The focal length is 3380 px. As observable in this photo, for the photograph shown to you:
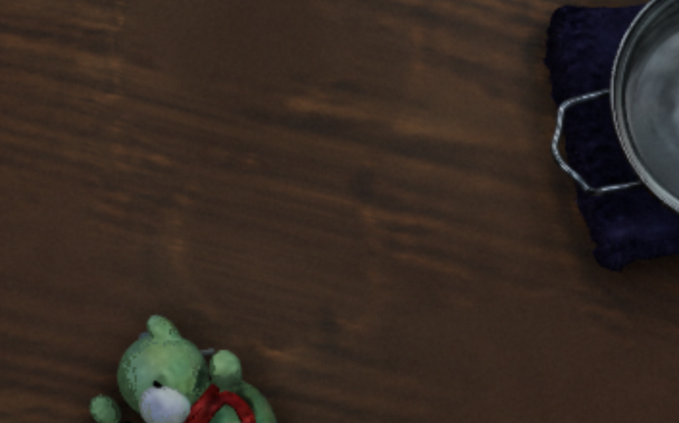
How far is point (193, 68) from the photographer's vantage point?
1.273m

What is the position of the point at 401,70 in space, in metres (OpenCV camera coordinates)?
(0.023, -0.053, 1.276)

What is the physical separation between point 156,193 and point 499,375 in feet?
0.474

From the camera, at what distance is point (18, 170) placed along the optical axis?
126.1 centimetres

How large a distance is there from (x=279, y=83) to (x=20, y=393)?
0.152m

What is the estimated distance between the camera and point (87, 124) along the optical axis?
1266mm

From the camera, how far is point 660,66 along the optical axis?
1256mm

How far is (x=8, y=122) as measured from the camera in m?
1.265

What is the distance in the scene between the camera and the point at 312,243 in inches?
49.63

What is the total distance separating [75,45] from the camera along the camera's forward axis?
1272 millimetres

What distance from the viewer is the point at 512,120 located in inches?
50.16

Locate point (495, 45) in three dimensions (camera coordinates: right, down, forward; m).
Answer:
(0.059, -0.063, 1.280)

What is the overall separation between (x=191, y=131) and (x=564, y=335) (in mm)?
159

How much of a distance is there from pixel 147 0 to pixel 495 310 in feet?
0.578

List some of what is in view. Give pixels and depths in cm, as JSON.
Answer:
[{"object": "green plush toy", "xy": [150, 383], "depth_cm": 121.7}]
